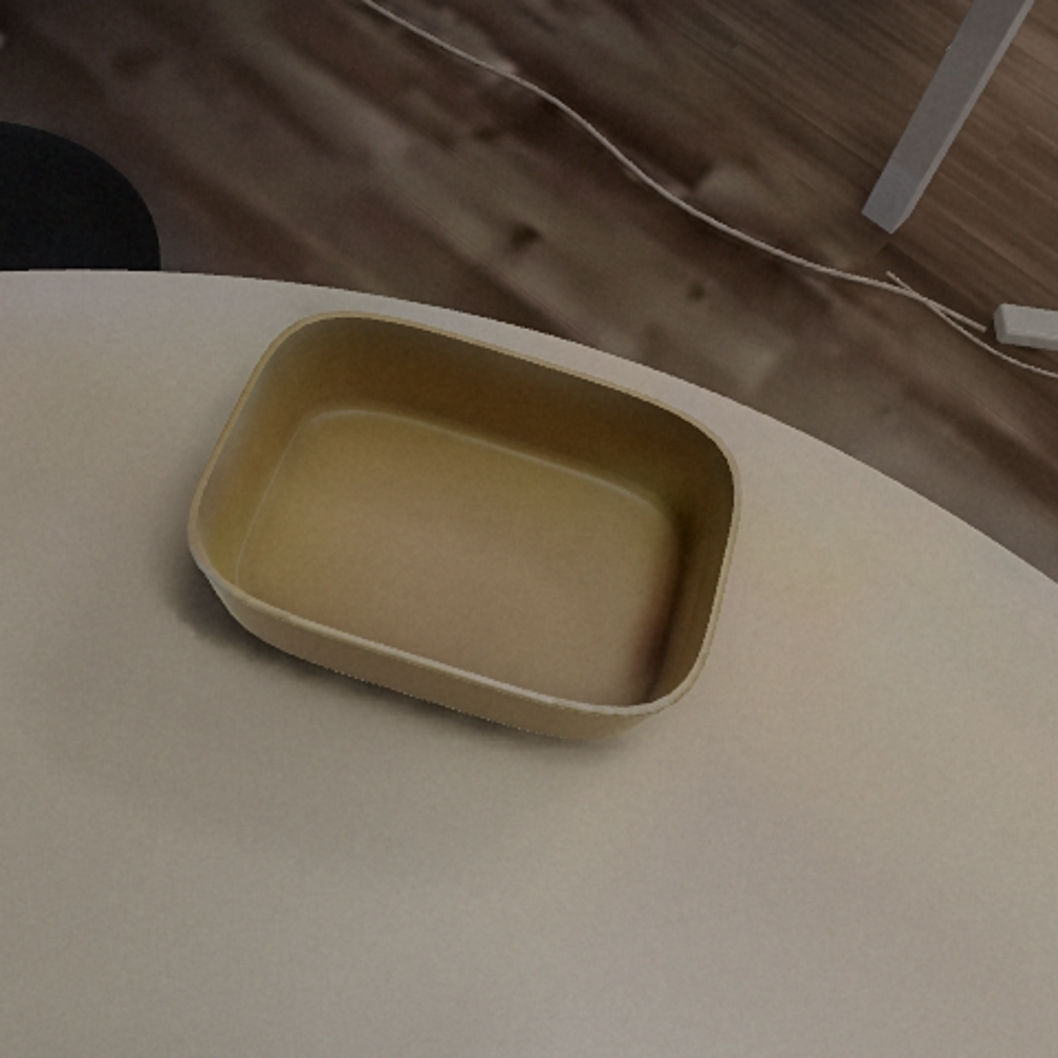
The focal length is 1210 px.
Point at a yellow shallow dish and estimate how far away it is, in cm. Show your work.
Pixel: (543, 602)
Opposite edges: (216, 445), (720, 604)
Size in pixels = sqrt((720 - 216)^2 + (604 - 445)^2) = 528 px
Actual size ≈ 17.2 cm
Depth = focal length * actual size / size in pixels = 1210 * 17.2 / 528 = 39.4 cm
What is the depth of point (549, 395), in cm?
42.6
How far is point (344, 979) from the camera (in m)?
0.358
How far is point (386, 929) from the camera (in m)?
0.367
